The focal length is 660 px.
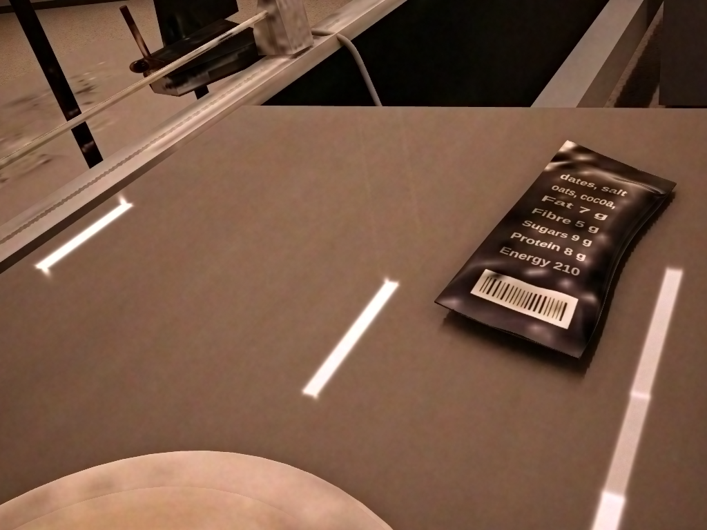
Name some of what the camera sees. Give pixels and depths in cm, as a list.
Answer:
- cord (360, 62): 91.5 cm
- black snack bar wrapper (530, 275): 24.4 cm

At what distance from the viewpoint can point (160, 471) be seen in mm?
154

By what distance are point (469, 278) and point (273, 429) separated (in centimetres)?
9.2

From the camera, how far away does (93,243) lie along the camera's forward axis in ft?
1.211

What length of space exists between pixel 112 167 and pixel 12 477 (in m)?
0.471

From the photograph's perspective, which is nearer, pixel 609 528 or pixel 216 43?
pixel 609 528

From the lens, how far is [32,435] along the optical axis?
24.8 cm

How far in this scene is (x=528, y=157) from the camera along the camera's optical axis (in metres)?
0.344

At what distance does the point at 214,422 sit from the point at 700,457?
0.504 feet

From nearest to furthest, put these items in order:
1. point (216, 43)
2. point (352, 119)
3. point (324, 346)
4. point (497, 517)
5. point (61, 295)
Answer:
point (497, 517) < point (324, 346) < point (61, 295) < point (352, 119) < point (216, 43)

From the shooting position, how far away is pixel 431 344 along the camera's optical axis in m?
0.243

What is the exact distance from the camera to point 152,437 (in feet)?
0.765

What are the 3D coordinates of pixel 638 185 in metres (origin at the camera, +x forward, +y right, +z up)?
(0.279, 0.120, 0.033)

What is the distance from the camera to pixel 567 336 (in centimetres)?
21.9

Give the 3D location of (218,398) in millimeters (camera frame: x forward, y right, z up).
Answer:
(243, -50, -49)

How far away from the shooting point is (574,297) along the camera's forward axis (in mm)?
229

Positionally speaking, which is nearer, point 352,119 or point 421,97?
point 352,119

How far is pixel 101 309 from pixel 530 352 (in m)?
0.198
